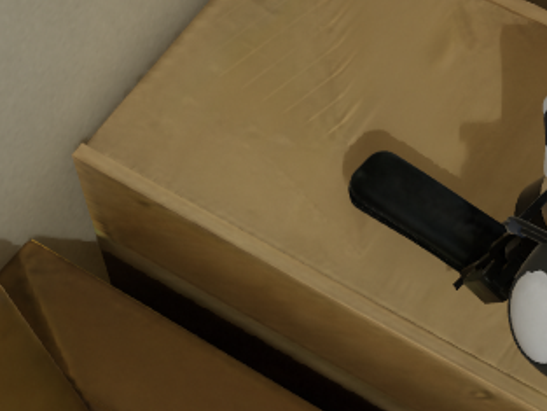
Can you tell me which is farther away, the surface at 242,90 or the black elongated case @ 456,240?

the surface at 242,90

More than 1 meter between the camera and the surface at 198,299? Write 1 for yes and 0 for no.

1

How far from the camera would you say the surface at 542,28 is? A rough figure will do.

1.6 meters

